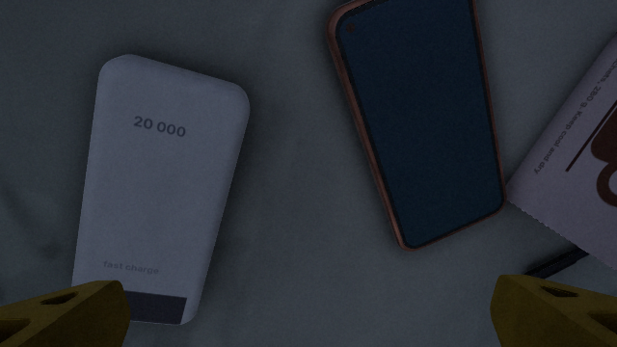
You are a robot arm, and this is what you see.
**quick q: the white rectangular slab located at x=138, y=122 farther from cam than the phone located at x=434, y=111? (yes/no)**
no

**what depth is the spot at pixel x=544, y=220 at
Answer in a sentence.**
Relative to the camera, the spot at pixel x=544, y=220 sits at a depth of 22.8 cm.

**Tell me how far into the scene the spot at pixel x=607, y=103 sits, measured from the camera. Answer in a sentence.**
The camera sees the spot at pixel x=607, y=103 at a depth of 21.8 cm.

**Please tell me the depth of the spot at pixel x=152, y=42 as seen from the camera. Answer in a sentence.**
The depth of the spot at pixel x=152, y=42 is 18.3 cm.

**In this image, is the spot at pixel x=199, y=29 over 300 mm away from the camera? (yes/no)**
no

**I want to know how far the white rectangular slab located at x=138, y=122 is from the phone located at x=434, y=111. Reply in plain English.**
Straight-line distance, the white rectangular slab located at x=138, y=122 to the phone located at x=434, y=111: 15.7 cm.

